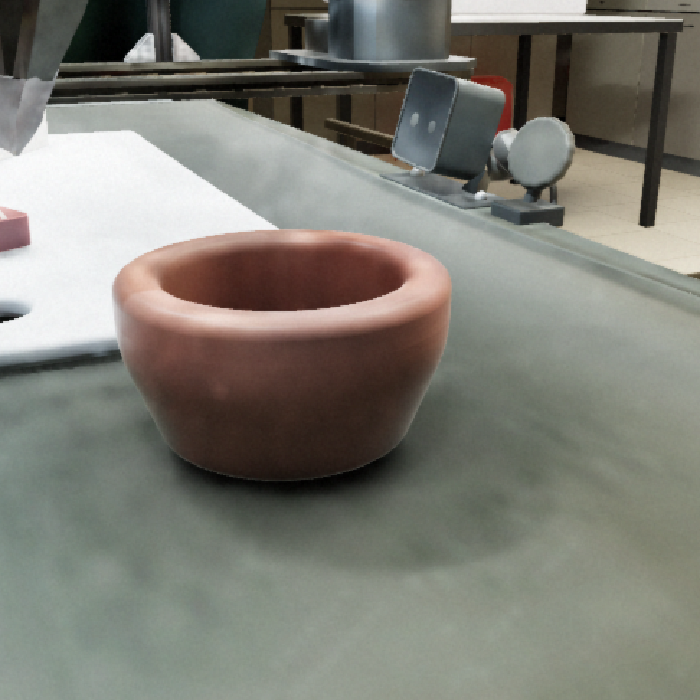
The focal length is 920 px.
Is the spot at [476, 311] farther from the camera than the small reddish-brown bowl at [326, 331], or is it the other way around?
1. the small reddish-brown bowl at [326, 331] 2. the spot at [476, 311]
2
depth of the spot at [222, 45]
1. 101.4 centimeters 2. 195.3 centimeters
1
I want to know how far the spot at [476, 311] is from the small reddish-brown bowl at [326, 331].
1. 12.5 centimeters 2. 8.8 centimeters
1
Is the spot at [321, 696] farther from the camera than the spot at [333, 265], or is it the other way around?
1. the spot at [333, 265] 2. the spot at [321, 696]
1
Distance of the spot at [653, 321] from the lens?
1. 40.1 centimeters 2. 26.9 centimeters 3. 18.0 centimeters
2
